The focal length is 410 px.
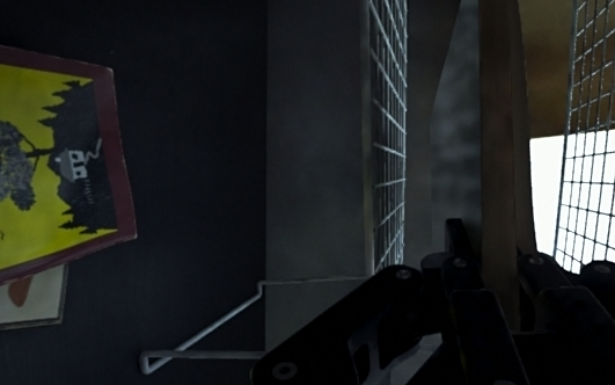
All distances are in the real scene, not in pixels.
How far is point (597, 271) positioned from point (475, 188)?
0.04m

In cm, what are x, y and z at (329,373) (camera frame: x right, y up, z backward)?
(0.6, -4.0, -8.5)

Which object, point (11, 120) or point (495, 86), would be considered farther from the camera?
point (11, 120)

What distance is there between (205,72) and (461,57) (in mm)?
334

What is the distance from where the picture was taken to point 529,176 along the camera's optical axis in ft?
0.38

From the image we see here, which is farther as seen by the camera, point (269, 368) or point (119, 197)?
point (119, 197)

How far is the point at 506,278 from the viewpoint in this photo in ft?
0.37

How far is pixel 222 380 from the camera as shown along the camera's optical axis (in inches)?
17.54

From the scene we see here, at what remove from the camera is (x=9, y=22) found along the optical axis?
0.889ft

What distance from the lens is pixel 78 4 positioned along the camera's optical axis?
313 millimetres

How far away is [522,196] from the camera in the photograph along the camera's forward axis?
121mm

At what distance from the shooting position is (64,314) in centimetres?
28.3

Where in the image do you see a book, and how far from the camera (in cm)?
[492, 213], 11.6 cm

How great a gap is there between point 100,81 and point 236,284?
271 mm

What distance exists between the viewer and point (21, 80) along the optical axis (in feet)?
0.77

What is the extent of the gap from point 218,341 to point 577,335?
414 mm

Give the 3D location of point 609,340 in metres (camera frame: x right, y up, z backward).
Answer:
(0.064, -0.031, -0.071)
